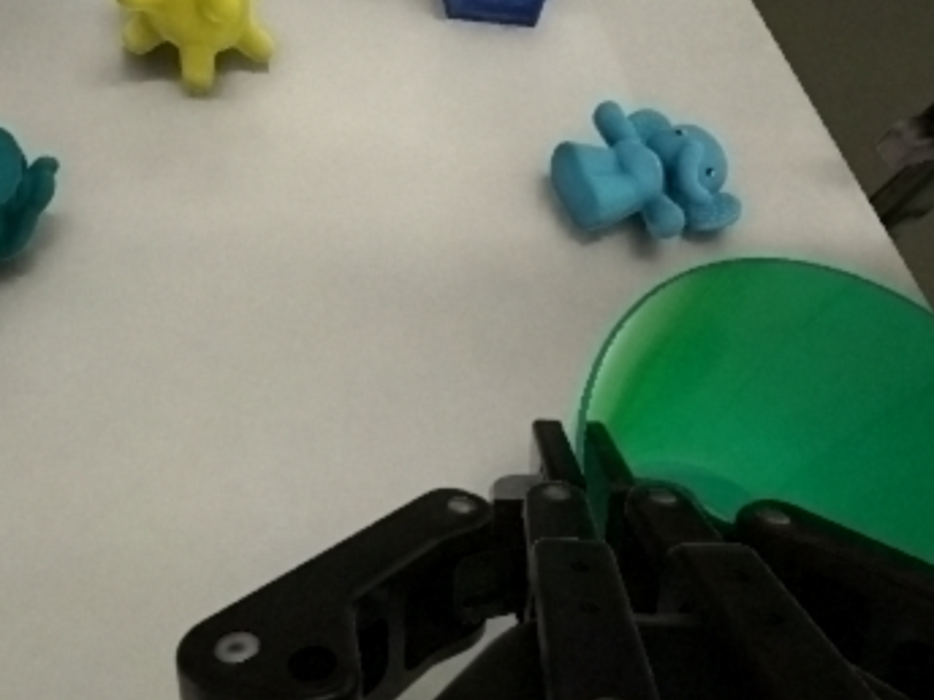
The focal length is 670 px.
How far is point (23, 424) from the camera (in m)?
0.225
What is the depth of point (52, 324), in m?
0.243
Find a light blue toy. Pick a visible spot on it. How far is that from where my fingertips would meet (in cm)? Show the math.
Where the fingertips would meet: pixel (565, 455), depth ≈ 17.0 cm
Light blue toy: pixel (661, 183), depth ≈ 31.5 cm
Forward = object depth - fingertip depth = 31.5 - 17.0 = 14.5 cm
Right of the fingertips ≈ 7.4 cm
Down from the fingertips ≈ -11.3 cm
Straight-line distance = sqrt(forward^2 + right^2 + down^2) = sqrt(14.5^2 + 7.4^2 + (-11.3)^2) = 19.8 cm
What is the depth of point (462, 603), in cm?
11.9
